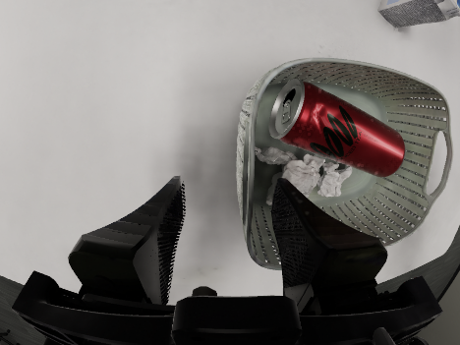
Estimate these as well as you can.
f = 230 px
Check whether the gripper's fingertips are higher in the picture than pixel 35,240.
yes
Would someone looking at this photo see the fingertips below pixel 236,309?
no
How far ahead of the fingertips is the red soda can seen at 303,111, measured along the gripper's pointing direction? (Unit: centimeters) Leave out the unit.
5.5
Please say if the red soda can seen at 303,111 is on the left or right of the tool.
right
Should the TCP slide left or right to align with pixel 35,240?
left
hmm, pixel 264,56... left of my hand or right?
right
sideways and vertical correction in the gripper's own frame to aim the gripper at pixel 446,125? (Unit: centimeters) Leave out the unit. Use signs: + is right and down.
21.5, -3.3
